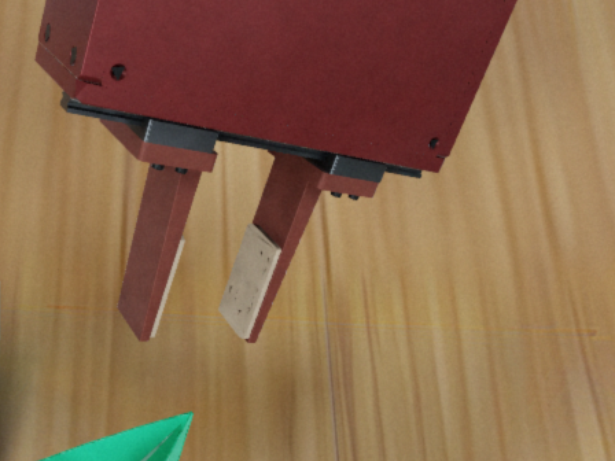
> Out of the spot at pixel 115,240 and the spot at pixel 471,44, which one is the farther away?
The spot at pixel 115,240 is the more distant one.
> Between the spot at pixel 212,247 and the spot at pixel 115,240, what's the distance?
Roughly 6.1 cm in a straight line.
> Not the pixel distance, the real one: how far is the spot at pixel 471,44 from the spot at pixel 595,453?
Best guess: 29.1 cm.
> the spot at pixel 479,169 or the spot at pixel 595,453 nearer to camera
Closer: the spot at pixel 595,453
